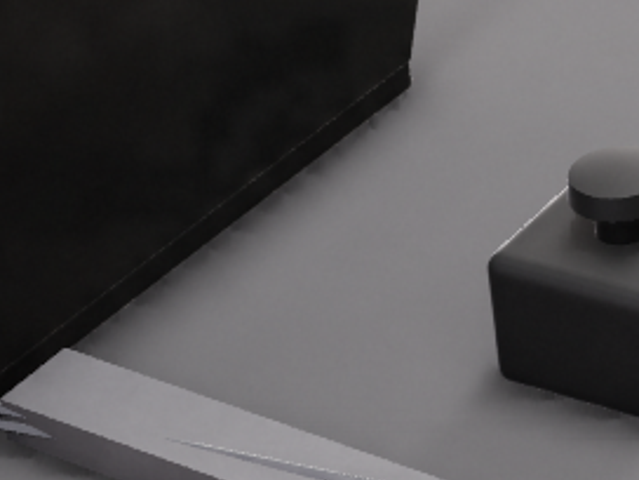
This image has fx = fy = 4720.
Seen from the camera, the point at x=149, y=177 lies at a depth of 6.2 feet.
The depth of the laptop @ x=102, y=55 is 5.9 feet.
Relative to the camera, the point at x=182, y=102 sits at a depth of 6.1 feet.
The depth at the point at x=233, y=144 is 6.3 feet.
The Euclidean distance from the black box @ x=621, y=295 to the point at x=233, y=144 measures 0.7 feet.
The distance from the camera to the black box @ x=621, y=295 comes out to 5.8 feet.
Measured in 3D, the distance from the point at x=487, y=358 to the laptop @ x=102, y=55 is 0.6 feet.
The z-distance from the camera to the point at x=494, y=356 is 6.1 feet.
